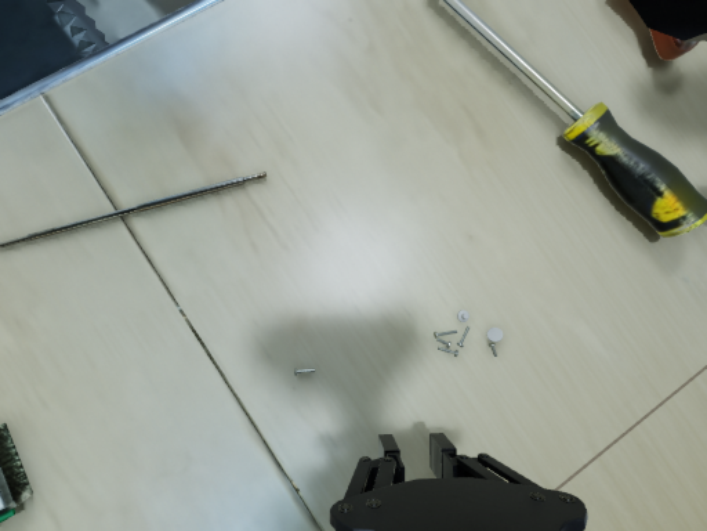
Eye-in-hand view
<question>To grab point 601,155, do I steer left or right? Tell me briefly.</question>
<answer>I'd say right.</answer>
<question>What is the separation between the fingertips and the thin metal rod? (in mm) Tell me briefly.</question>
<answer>About 258 millimetres from the thin metal rod.</answer>
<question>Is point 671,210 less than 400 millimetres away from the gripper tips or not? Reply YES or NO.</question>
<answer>YES.</answer>
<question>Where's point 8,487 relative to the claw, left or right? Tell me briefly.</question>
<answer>Pretty sure it's left.</answer>
